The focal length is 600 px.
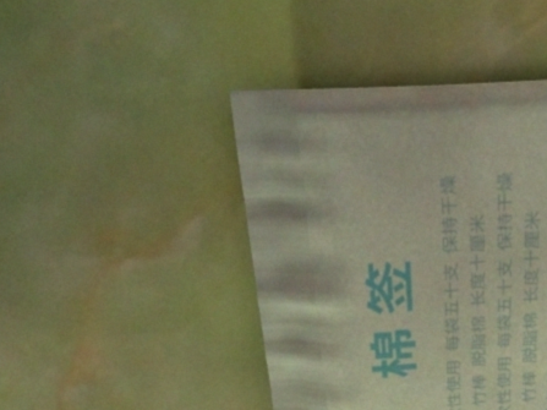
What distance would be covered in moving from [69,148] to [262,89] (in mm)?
40

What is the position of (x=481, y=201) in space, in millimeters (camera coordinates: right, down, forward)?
(41, -1, 113)

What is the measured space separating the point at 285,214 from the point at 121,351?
0.051 metres

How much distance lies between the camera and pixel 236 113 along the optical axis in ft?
0.399

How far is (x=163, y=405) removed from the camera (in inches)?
5.72

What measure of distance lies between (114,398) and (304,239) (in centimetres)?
6.1

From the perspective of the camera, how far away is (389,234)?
11.7 centimetres

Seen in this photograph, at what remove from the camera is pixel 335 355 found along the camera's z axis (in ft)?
0.413

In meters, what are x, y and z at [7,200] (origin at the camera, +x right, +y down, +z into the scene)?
(-0.052, 0.000, 0.138)

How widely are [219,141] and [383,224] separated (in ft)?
0.122

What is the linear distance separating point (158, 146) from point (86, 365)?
0.176 ft

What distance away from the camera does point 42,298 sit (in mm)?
143

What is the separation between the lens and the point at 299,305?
12.7 cm

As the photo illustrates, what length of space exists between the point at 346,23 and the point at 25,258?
83mm

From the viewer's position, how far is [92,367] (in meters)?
0.145

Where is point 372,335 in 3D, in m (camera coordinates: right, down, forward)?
(0.021, 0.027, 0.123)

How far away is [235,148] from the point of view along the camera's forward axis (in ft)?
0.419

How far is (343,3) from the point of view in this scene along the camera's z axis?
11.8 cm
